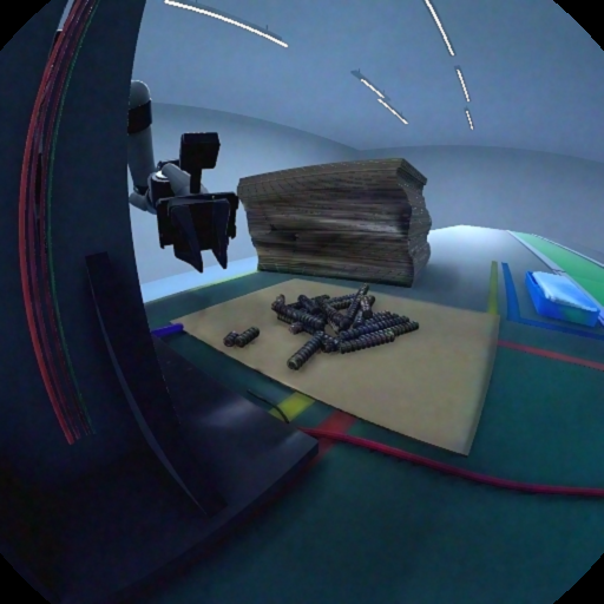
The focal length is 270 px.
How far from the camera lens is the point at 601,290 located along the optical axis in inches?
14.34

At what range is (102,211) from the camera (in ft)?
0.277

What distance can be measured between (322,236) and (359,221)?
0.082 metres

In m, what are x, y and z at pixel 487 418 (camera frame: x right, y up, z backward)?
(0.122, -0.077, -0.137)

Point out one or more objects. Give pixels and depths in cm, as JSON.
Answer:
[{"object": "dark ribbed rod", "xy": [353, 347], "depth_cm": 23.2}, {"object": "blue bin", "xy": [563, 295], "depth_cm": 25.3}]

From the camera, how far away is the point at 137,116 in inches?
15.54

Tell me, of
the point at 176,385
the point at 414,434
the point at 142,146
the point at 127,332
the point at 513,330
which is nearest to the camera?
the point at 127,332

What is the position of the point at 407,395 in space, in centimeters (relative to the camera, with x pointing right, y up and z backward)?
(7.3, -6.5, -16.9)

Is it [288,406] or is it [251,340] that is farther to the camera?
[251,340]

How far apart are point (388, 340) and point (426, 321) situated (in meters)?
0.075

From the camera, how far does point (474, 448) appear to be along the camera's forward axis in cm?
11.7

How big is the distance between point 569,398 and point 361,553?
0.643 feet

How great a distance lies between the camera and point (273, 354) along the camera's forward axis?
0.771 feet

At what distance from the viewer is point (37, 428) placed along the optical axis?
67 millimetres

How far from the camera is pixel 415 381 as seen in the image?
0.184 m

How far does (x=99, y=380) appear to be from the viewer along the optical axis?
93 mm

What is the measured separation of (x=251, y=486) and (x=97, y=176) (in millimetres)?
144

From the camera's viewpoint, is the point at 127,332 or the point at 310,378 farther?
the point at 310,378
